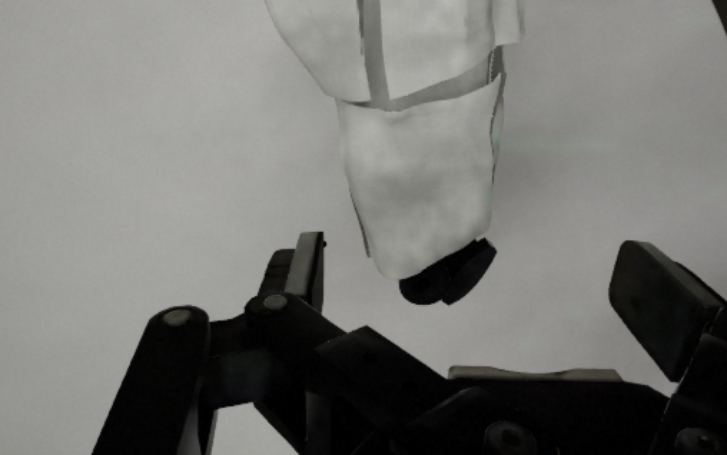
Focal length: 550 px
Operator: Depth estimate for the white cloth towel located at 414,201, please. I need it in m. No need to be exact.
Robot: 0.23
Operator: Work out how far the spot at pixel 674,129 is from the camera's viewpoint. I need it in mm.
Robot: 494
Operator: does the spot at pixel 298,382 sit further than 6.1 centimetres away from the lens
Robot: yes
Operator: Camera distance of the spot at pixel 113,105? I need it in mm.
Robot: 475
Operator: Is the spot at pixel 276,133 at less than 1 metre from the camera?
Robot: yes
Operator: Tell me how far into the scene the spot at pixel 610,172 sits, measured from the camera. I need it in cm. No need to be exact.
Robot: 51
